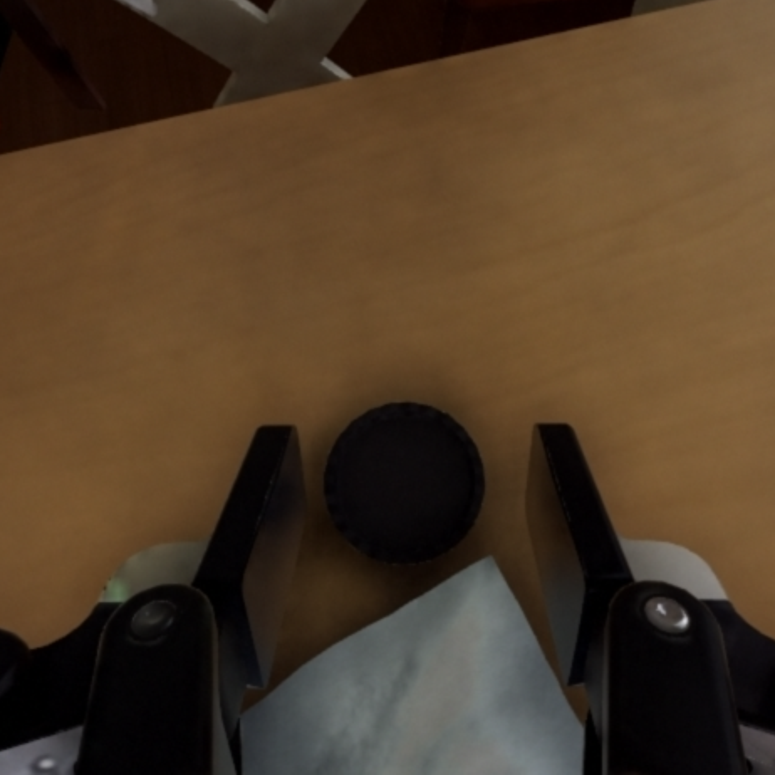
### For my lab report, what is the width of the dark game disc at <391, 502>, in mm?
About 33 millimetres

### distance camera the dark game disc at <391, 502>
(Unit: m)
About 0.122 metres

